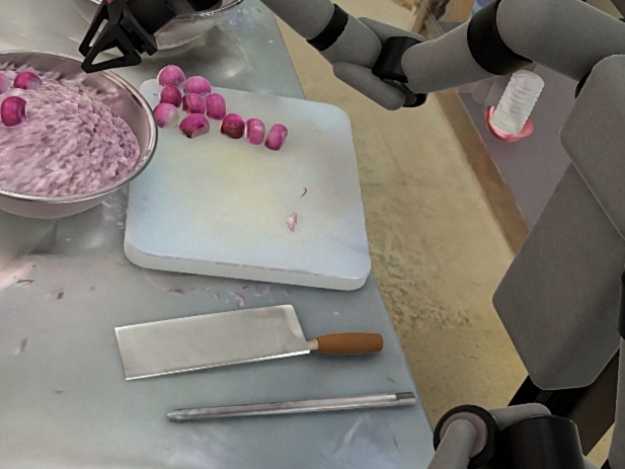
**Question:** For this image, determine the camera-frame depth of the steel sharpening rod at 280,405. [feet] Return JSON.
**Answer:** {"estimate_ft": 3.9}

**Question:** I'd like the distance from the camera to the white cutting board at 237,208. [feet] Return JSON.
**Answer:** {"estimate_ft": 4.6}

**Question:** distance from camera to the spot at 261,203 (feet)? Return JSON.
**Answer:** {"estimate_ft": 4.7}

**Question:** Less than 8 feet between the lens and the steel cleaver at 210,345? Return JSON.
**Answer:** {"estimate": true}

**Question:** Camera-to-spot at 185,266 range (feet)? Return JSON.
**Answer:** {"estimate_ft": 4.3}

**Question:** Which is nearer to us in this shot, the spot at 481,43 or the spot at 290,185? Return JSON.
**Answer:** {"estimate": "spot at 481,43"}

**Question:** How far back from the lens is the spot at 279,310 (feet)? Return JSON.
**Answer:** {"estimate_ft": 4.3}

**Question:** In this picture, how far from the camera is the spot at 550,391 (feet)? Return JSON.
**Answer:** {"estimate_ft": 4.7}

